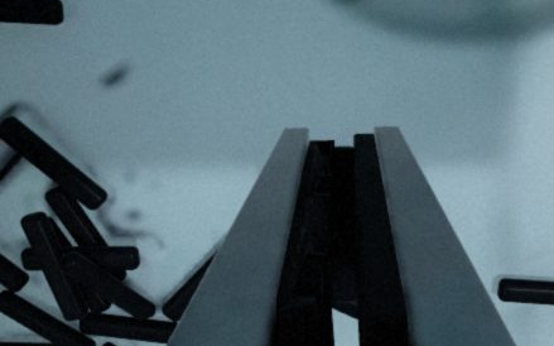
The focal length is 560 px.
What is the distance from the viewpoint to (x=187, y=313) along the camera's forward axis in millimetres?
41

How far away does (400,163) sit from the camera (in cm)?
6.8

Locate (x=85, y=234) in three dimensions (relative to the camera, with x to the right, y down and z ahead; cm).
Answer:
(-4.2, 1.3, 12.9)

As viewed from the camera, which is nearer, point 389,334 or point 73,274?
point 389,334

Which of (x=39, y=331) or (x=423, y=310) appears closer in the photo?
(x=423, y=310)

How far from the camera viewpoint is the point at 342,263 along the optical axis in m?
0.087

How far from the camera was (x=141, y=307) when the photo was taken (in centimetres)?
13.2

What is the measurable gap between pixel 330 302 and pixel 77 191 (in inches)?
3.11

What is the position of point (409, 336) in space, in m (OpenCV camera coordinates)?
(0.009, 0.011, 0.039)

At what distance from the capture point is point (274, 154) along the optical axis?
0.074 meters

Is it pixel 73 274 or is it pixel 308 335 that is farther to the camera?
pixel 73 274

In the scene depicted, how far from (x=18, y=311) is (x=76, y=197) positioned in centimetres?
3.4

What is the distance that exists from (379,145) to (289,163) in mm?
13

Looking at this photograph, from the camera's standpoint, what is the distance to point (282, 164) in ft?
0.229

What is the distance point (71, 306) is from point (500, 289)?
0.310 ft

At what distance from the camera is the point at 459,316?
38 millimetres

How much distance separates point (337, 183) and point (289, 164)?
0.015 meters

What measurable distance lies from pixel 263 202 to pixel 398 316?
2.3cm

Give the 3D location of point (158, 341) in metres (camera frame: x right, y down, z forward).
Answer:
(-0.028, 0.040, 0.137)

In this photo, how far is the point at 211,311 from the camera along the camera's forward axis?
0.041 metres

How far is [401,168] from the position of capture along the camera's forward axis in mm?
66
